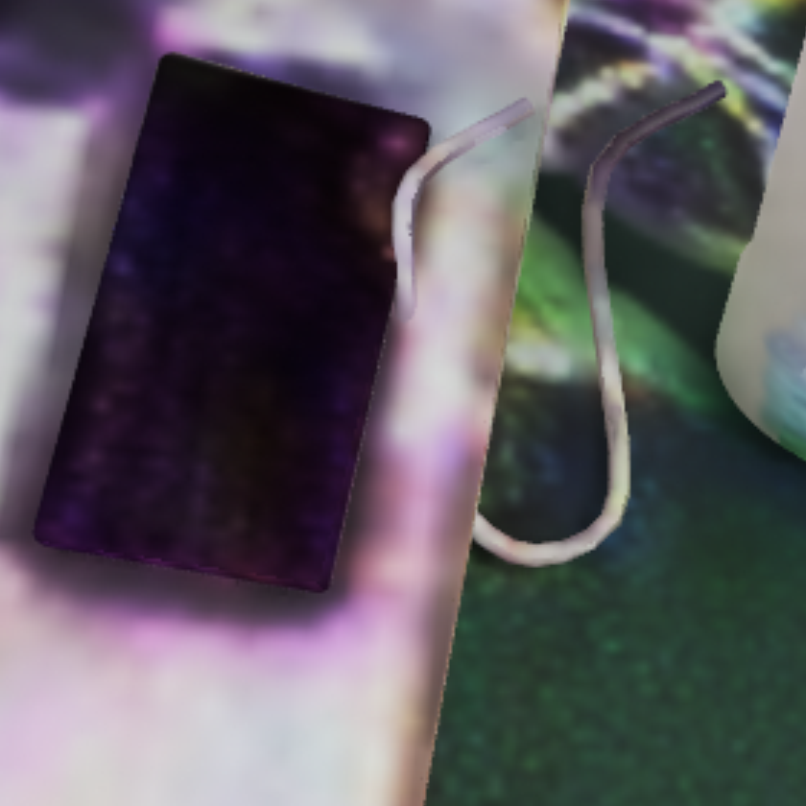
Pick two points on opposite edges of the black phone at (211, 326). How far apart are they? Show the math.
True span: about 7.3 cm
Edges: (95, 295), (376, 370)
Span in the image = sqrt((376 - 95)^2 + (370 - 295)^2) = 291 px
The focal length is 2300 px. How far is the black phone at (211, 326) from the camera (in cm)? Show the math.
Distance = focal length * true span / span in the image = 2300 * 7.3 / 291 = 57.7 cm
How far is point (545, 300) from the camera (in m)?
0.649
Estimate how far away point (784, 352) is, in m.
0.596
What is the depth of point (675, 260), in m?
0.662
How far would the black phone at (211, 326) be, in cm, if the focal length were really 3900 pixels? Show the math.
Distance = focal length * true span / span in the image = 3900 * 7.3 / 291 = 97.8 cm
